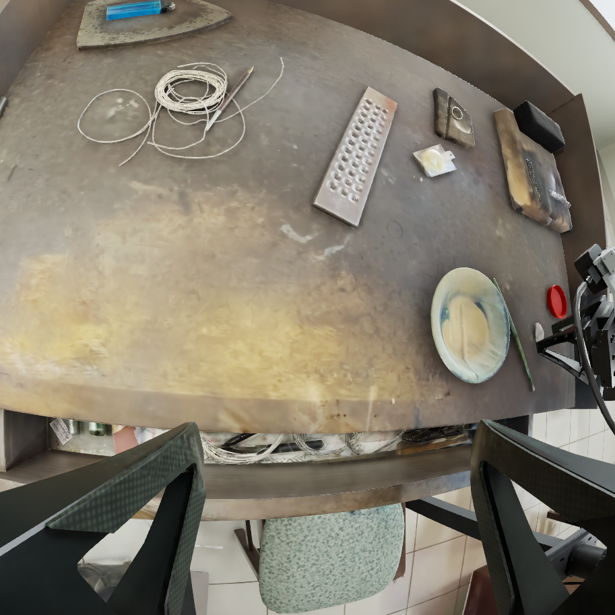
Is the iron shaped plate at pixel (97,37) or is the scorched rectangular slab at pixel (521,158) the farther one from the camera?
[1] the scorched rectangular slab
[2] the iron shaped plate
[1]
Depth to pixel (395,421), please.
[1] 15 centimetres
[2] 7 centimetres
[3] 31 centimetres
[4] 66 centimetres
[3]
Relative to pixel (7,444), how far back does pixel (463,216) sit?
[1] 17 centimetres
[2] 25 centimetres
[1]
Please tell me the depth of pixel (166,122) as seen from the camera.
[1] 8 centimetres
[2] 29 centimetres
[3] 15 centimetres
[2]
